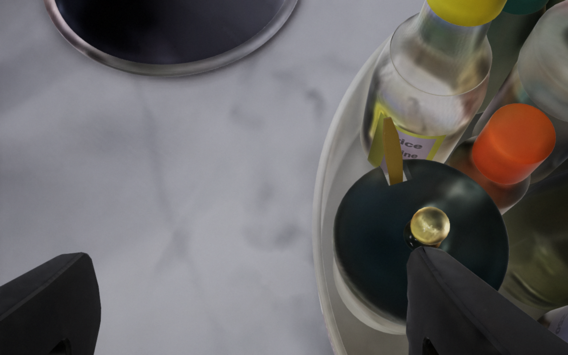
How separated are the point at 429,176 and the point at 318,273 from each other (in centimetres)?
6.5

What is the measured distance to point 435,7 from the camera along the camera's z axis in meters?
0.21

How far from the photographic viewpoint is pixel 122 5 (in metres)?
0.38

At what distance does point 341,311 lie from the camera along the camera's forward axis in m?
0.30

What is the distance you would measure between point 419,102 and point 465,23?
4.9cm

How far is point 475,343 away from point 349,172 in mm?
270

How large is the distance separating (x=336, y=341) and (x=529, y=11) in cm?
17.4

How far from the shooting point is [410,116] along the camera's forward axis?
259mm

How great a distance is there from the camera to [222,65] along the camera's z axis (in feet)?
1.23

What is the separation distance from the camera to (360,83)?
27.8cm

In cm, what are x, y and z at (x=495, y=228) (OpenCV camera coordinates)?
(8.9, 2.1, 23.5)

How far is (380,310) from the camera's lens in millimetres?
225

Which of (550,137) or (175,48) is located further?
(175,48)

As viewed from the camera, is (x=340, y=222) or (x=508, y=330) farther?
(x=340, y=222)

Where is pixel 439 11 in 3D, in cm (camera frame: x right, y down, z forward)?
(5.8, -6.2, 20.9)

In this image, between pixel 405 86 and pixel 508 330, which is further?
pixel 405 86

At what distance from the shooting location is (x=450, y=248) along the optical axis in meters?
0.23
